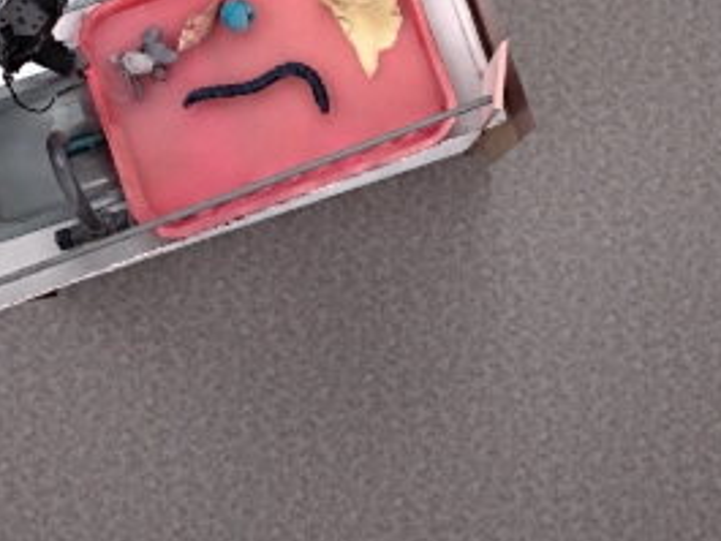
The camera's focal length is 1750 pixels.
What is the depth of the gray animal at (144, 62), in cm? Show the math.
Physical span ≈ 6.3 cm
Opposite edges: (125, 77), (168, 46)
Span in the image = √((168 − 125)² + (77 − 46)²) = 53 px
Depth = focal length × physical span / span in the image = 1750 × 6.3 / 53 = 208.0 cm
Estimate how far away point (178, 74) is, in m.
2.110
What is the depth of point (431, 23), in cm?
212.0
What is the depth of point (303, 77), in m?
2.096
